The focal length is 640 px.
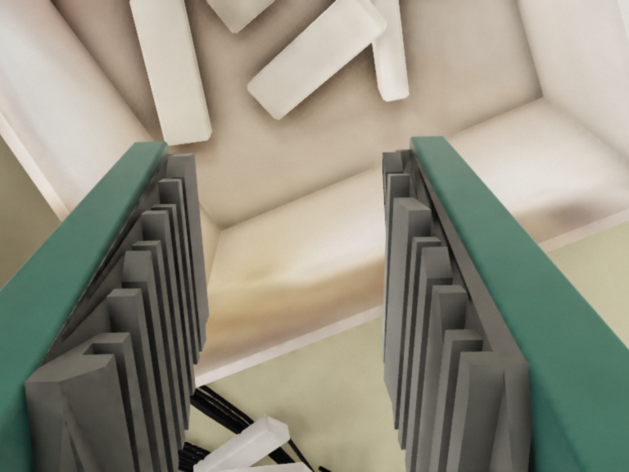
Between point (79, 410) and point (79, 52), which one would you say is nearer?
point (79, 410)

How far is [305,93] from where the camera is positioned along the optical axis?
13.7 centimetres

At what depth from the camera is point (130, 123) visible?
0.143 metres

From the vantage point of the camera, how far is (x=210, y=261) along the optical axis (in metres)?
0.146

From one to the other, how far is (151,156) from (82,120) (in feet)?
0.197

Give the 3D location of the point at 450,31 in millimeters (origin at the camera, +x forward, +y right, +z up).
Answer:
(141, 30, 45)

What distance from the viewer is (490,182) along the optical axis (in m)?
0.125

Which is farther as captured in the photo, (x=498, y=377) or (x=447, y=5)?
(x=447, y=5)

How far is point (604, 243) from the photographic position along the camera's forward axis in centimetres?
16.9

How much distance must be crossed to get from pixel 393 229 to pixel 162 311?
2.4 centimetres

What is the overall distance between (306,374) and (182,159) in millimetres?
127

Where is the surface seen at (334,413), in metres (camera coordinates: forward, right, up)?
(0.193, 0.006, -0.054)

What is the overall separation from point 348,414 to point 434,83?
102 millimetres

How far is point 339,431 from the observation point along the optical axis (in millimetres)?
197

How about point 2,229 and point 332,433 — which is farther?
point 332,433

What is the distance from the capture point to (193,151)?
0.152 meters

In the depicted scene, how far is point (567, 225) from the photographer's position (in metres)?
0.102

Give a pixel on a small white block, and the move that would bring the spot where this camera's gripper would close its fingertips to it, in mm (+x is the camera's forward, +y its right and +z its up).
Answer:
(184, 121), offset (61, -26, 25)
